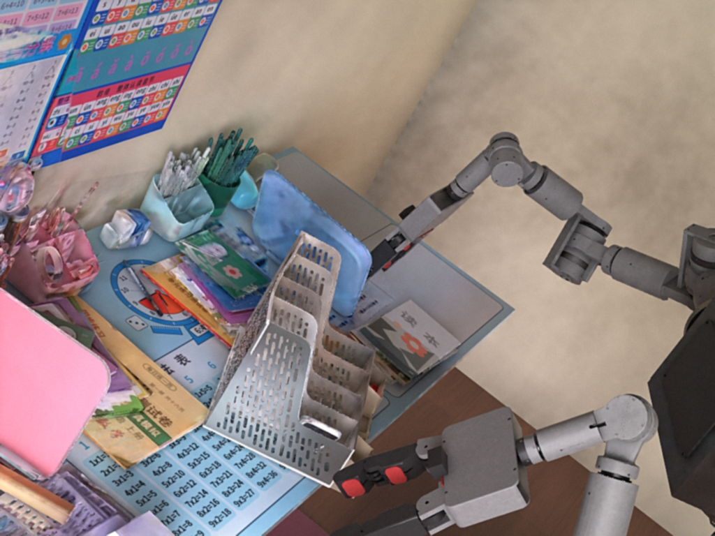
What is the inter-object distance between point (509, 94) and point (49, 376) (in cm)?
228.1

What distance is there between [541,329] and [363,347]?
5.531 ft

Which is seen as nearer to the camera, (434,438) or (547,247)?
(434,438)

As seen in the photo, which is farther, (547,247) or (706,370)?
(547,247)

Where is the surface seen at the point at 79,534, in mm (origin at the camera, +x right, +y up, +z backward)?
(-420, -403, -1926)

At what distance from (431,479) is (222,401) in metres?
1.632

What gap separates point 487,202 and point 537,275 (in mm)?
282

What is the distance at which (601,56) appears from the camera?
12.344ft

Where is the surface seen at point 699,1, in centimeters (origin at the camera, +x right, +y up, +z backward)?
(96.2, 75.2, -359.1)

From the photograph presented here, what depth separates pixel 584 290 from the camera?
157.49 inches

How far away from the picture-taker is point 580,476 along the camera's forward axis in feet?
13.537

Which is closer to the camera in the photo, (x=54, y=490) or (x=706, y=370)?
(x=54, y=490)

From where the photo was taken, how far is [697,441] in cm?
207.9

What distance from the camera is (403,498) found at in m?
3.619

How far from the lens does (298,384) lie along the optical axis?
2.197 m

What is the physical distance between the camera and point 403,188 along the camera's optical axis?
13.732 feet

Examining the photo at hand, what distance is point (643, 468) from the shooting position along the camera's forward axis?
13.402ft
